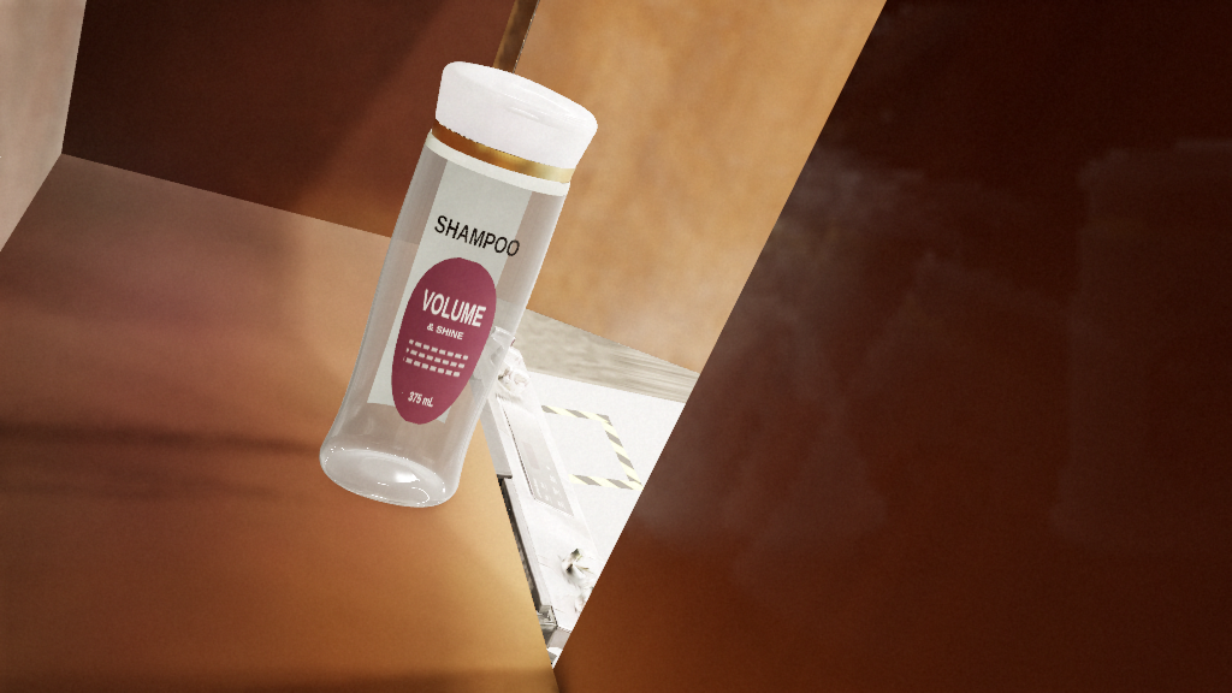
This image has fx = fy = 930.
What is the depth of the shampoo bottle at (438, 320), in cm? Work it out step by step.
Real span ≈ 6.6 cm
Opposite edges: (374, 297), (509, 345)
Span in the image = √((509 - 374)² + (345 - 297)²) = 143 px
Distance = focal length × real span / span in the image = 930 × 6.6 / 143 = 42.9 cm
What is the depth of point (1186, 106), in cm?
19.8
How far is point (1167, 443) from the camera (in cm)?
18.6
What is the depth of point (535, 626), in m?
0.430
